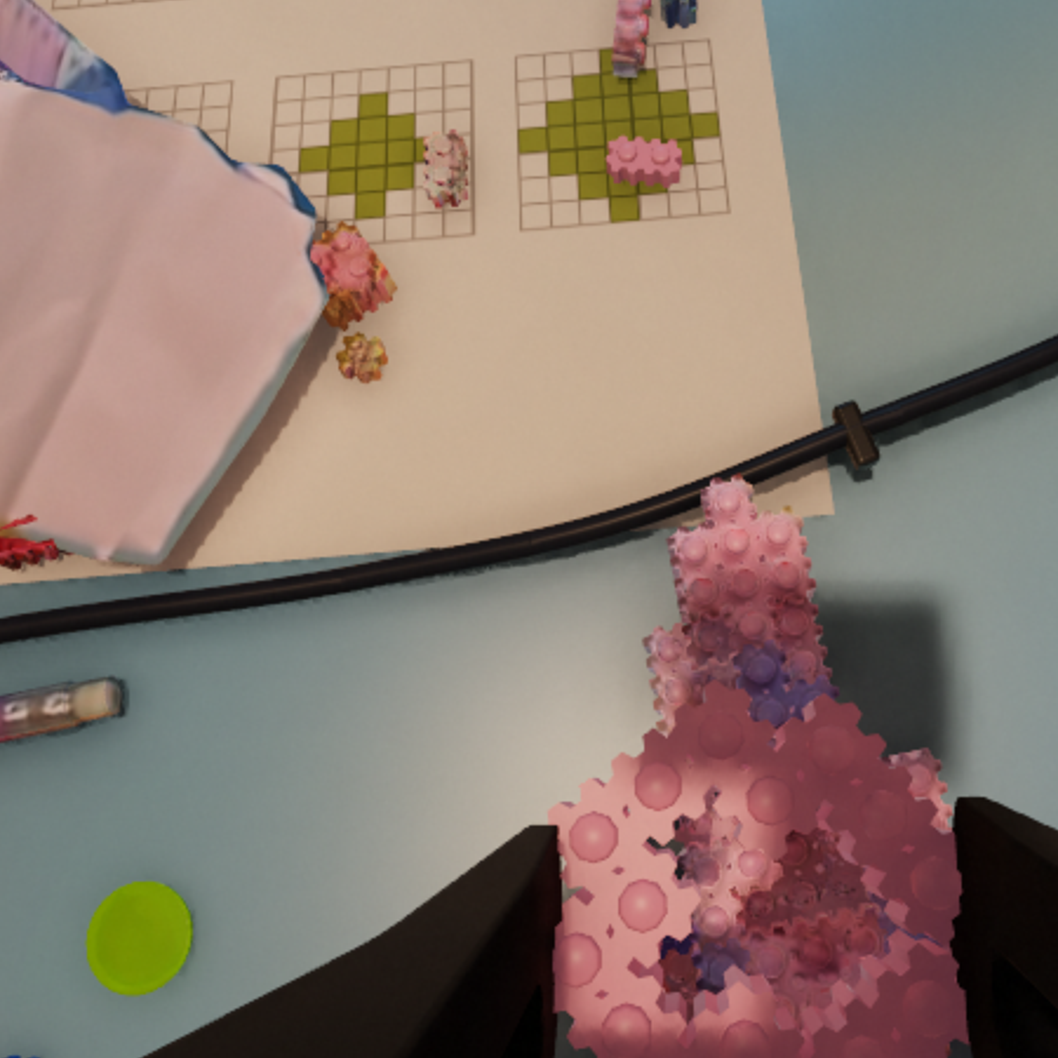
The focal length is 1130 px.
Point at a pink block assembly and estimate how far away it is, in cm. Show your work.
Pixel: (824, 772)
Edge pixels: (561, 916), (959, 904)
Span in pixels = √((959 − 561)² + (916 − 904)²) = 398 px
Real span ≈ 3.5 cm
Distance from the camera = focal length × real span / span in pixels = 1130 × 3.5 / 398 = 9.9 cm
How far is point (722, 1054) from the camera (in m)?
0.097
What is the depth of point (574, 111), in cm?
25.7
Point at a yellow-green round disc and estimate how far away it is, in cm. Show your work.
Pixel: (130, 922)
Edge pixels: (94, 916), (184, 961)
Span in pixels = √((184 − 94)² + (961 − 916)²) = 101 px
Real span ≈ 1.9 cm
Distance from the camera = focal length × real span / span in pixels = 1130 × 1.9 / 101 = 21.3 cm
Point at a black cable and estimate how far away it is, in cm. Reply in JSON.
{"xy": [624, 520], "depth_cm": 21.9}
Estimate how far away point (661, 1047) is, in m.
0.099
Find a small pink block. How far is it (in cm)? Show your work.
Pixel: (621, 156)
Edge pixels: (606, 158), (681, 164)
Span in pixels = √((681 − 606)² + (164 − 158)²) = 75 px
Real span ≈ 1.6 cm
Distance from the camera = focal length × real span / span in pixels = 1130 × 1.6 / 75 = 24.1 cm
